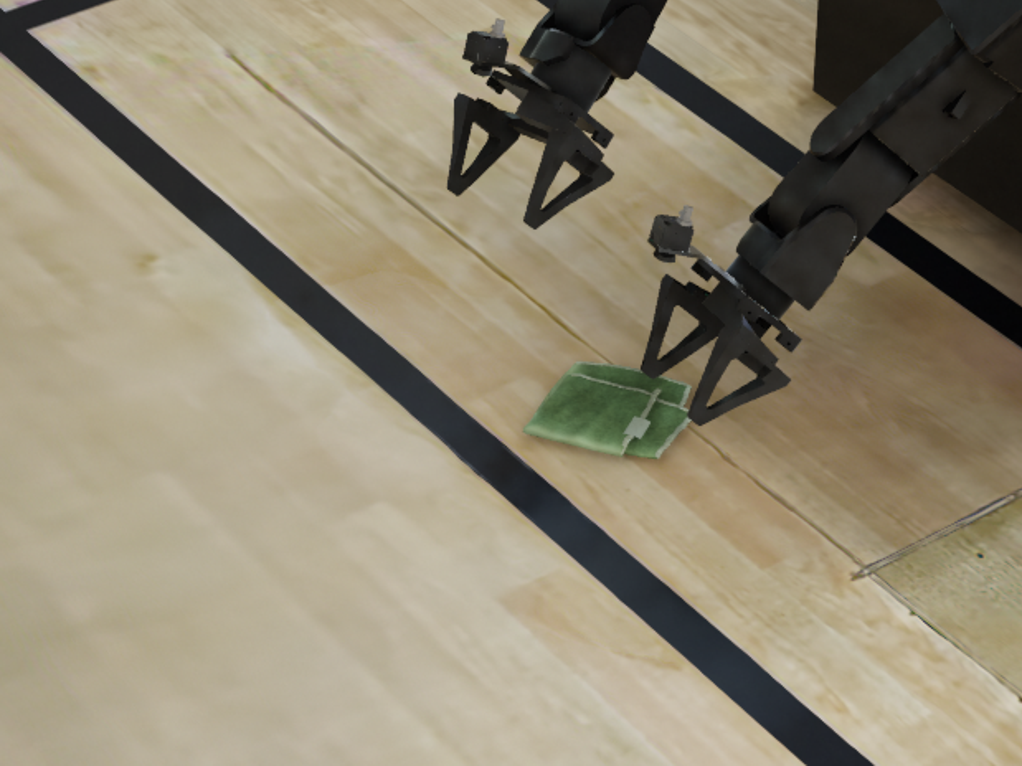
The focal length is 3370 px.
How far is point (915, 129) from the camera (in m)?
2.581
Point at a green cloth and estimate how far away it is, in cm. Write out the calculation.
Pixel: (595, 403)
Edge pixels: (548, 393), (686, 426)
Apparent size = √((686 − 548)² + (426 − 393)²) = 142 px
True size ≈ 11.9 cm
Distance from the camera = focal length × true size ÷ apparent size = 3370 × 11.9 ÷ 142 = 282.4 cm
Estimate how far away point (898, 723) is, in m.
2.435
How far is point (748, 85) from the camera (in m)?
3.112
